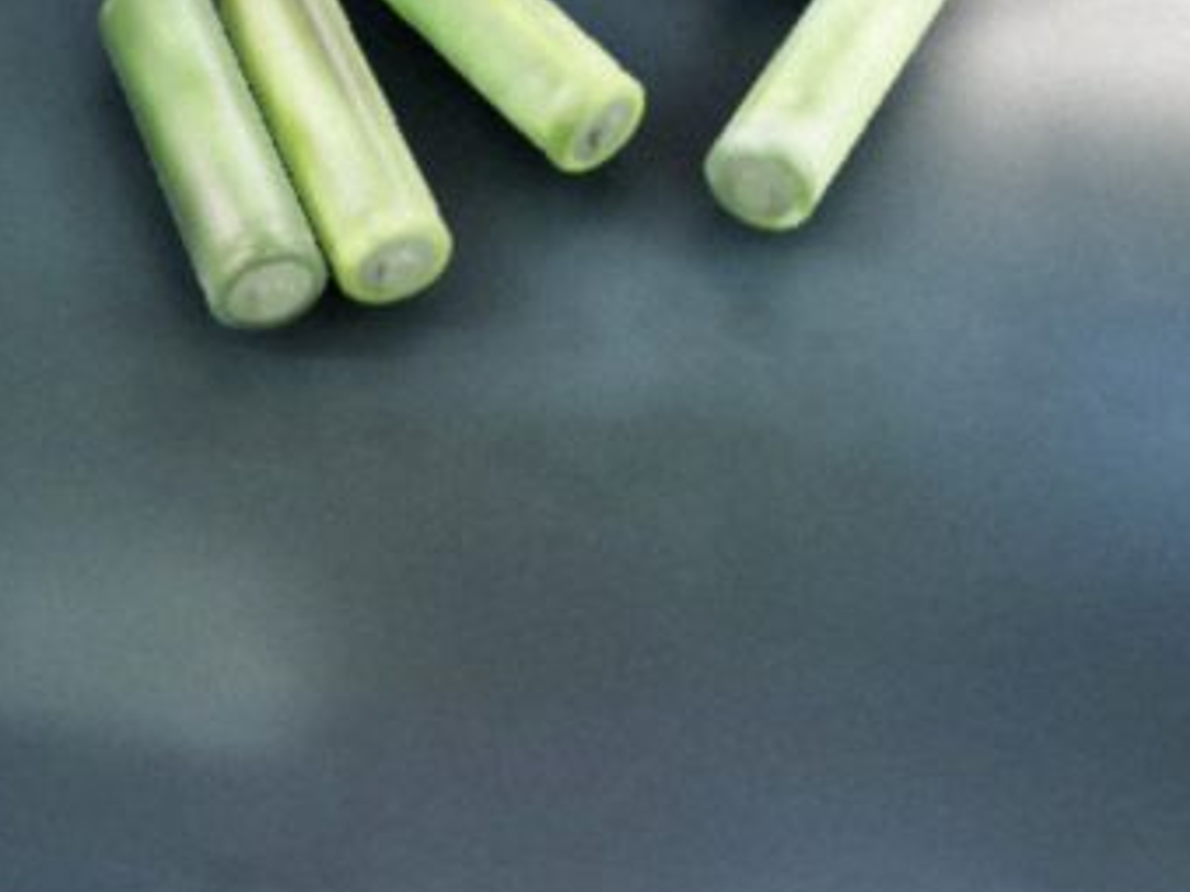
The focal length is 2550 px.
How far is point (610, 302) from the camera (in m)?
0.306
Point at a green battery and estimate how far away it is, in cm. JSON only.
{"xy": [218, 134], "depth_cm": 30.0}
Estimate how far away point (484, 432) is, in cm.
29.2
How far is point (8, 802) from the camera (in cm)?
25.7
